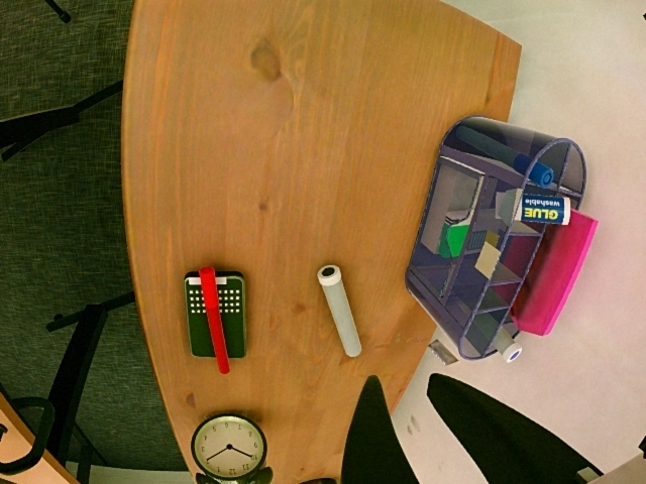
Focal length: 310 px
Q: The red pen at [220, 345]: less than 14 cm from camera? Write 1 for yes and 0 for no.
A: 0
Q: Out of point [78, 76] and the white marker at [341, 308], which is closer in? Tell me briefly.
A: The white marker at [341, 308] is in front.
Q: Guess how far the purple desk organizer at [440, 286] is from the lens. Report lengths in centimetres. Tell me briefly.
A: I'd say 27.4 cm.
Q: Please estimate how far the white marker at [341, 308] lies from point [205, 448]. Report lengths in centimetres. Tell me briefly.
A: I'd say 25.2 cm.
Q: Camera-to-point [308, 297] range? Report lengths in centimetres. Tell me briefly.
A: Roughly 31.0 cm from the viewpoint.
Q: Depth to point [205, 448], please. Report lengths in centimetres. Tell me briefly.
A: 31.3 cm from the camera.
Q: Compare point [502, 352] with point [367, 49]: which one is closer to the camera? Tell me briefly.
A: Point [367, 49] is closer.
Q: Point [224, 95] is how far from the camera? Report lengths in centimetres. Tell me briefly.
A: I'd estimate 20.5 cm.
